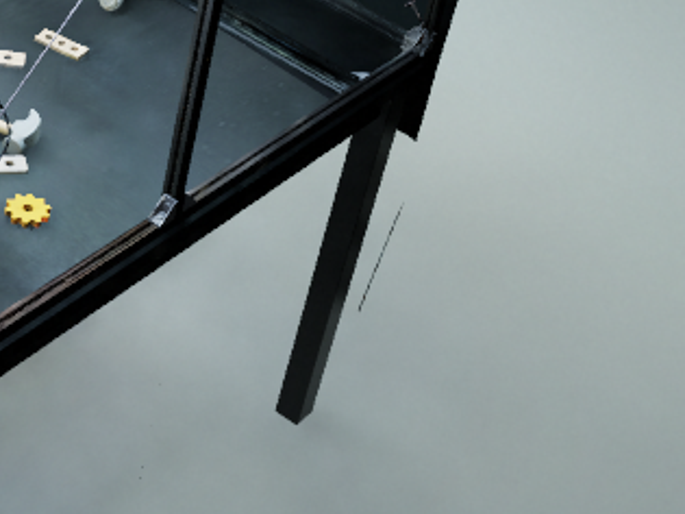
Is pixel (25, 284) more distant from the camera than 100 cm?
(A) Yes
(B) No
=> A
Depth ordering question: pixel (101, 3) in front of pixel (18, 303) relative to the camera?
(A) No
(B) Yes
=> A
In this picture, how far from the camera is pixel (303, 406)?
(A) 278 cm
(B) 169 cm
=> A
From the camera, how far is pixel (64, 234)?
(A) 190 cm
(B) 370 cm
=> A
what depth is pixel (131, 162) at
(A) 203 cm
(B) 421 cm
=> A
dist pixel (131, 162) to pixel (18, 303)?
(A) 20 cm
(B) 33 cm
=> B
How far is pixel (25, 284) away from pixel (101, 3)?
(A) 61 cm
(B) 28 cm
=> A
